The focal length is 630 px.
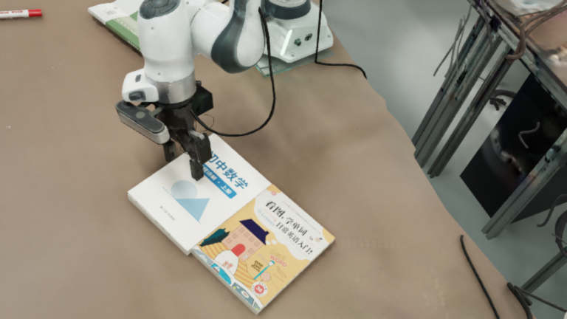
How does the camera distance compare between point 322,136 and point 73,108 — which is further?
point 322,136

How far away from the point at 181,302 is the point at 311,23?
747 mm

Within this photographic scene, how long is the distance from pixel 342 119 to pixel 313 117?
0.072 meters

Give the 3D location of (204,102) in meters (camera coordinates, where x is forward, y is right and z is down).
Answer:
(1.167, -0.148, -0.107)

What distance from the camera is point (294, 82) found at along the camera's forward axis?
1523 mm

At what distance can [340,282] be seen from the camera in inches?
47.73

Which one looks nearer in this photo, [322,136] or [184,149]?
[184,149]

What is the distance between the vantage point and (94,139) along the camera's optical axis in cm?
130.5

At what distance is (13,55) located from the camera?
1403mm

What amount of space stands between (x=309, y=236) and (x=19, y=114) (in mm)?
656

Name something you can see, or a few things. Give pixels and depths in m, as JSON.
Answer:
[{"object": "whiteboard marker", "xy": [20, 13], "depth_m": 1.465}, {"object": "orange book", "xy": [266, 261], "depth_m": 1.191}, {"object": "white book", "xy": [168, 195], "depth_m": 1.231}]

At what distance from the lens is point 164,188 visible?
4.061ft

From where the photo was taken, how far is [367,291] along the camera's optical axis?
47.71 inches

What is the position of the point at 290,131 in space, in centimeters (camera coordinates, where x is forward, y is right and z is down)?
(142.3, 1.6, -6.3)

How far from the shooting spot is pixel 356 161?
140.7cm

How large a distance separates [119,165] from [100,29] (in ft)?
1.341

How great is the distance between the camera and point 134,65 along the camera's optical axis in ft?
4.775

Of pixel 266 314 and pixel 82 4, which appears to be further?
pixel 82 4
